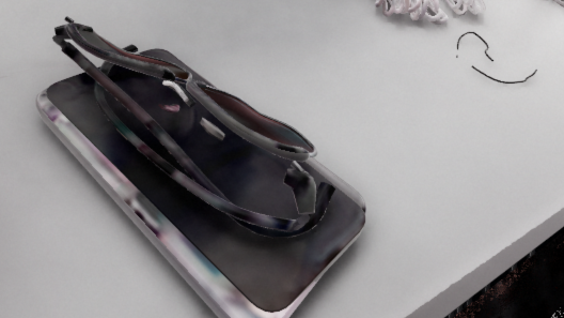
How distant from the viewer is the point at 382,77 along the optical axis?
247 millimetres

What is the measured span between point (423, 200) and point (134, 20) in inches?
7.83

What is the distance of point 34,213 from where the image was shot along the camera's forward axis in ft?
0.51

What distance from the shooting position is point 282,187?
16.3 cm

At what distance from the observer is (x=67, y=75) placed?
0.21 metres

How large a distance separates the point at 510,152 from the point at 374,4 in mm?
162

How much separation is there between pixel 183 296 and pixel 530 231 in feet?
0.50

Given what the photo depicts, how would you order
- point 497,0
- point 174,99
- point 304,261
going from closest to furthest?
point 304,261 < point 174,99 < point 497,0

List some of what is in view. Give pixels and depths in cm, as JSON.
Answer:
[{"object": "glasses", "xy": [226, 105], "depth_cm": 15.4}]

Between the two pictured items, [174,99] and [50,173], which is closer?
[50,173]

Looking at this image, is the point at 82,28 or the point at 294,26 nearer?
the point at 82,28

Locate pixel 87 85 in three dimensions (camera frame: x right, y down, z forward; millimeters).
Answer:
(-89, -34, 191)

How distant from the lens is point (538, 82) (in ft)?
0.88

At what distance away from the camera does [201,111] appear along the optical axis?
0.19 meters

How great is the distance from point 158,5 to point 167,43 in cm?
4.4

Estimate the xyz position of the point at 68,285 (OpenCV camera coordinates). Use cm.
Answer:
(-7.1, 4.2, 13.9)

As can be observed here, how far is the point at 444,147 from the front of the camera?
0.21 meters

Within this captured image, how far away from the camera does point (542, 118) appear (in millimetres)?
240
